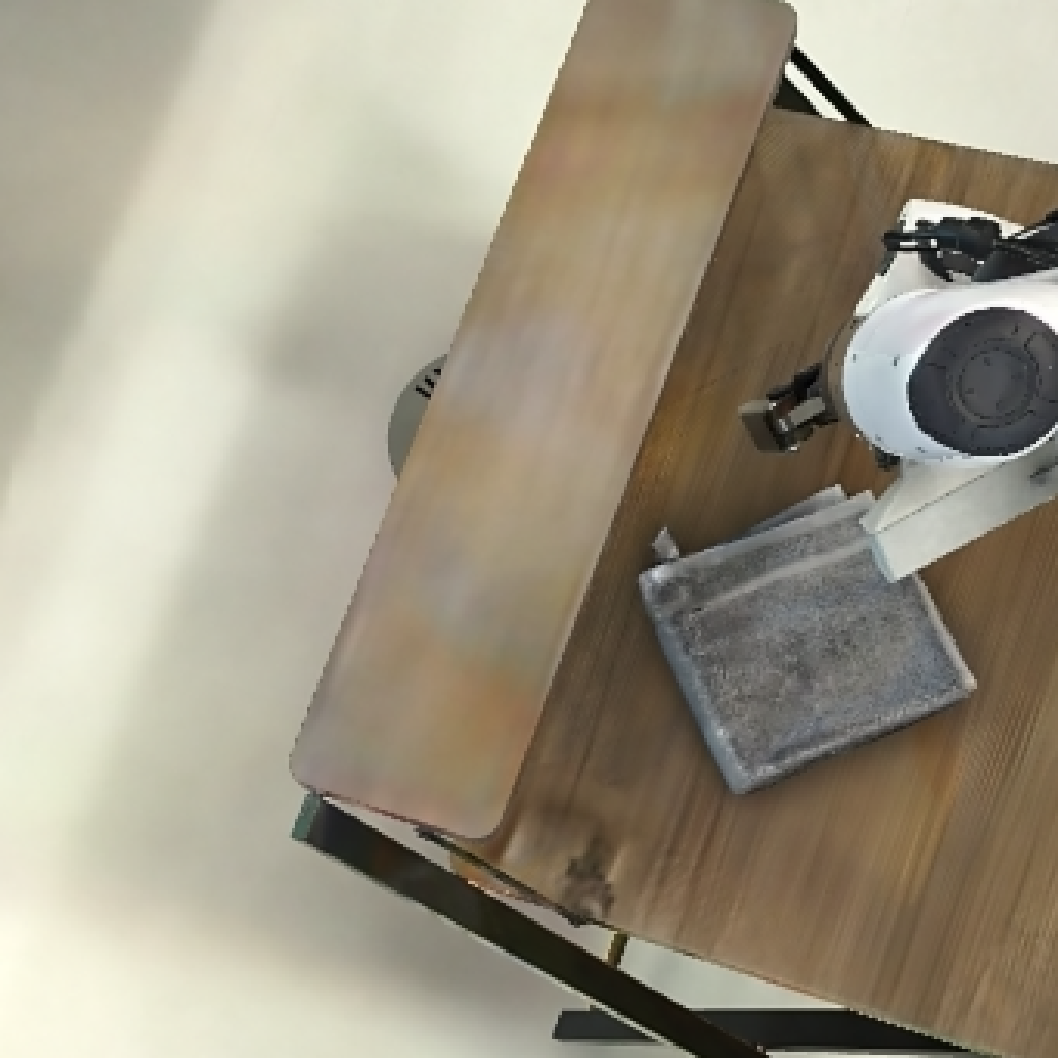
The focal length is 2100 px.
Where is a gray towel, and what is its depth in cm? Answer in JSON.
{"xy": [808, 640], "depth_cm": 142.4}
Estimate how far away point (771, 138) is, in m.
1.559
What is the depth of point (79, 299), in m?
2.477
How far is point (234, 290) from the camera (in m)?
2.434
